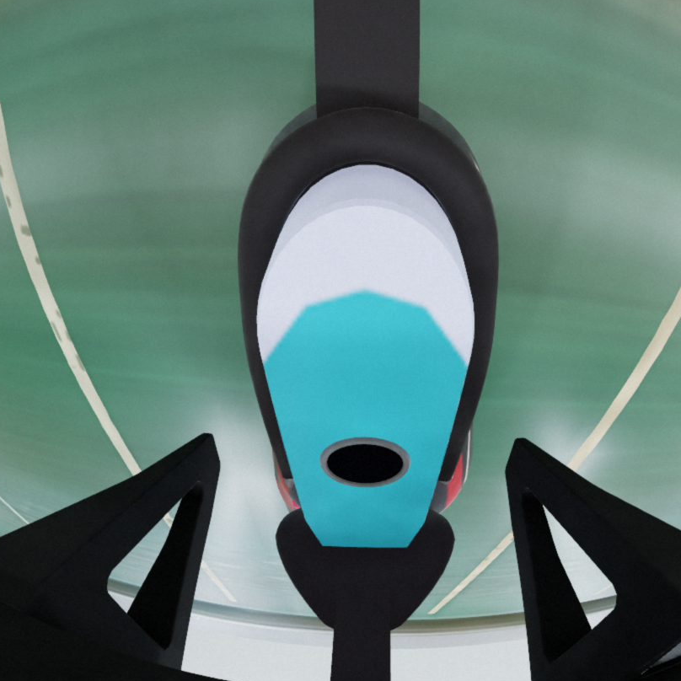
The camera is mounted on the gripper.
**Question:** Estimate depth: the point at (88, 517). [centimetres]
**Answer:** ~6.2 centimetres

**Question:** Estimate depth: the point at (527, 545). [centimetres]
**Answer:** ~9.0 centimetres

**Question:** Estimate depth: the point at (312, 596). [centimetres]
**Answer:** ~7.3 centimetres

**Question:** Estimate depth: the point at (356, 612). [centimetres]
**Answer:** ~6.8 centimetres

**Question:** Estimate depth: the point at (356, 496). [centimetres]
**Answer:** ~6.6 centimetres

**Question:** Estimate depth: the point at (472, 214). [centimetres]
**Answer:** ~5.3 centimetres

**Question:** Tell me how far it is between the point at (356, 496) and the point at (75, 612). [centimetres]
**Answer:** ~5.5 centimetres

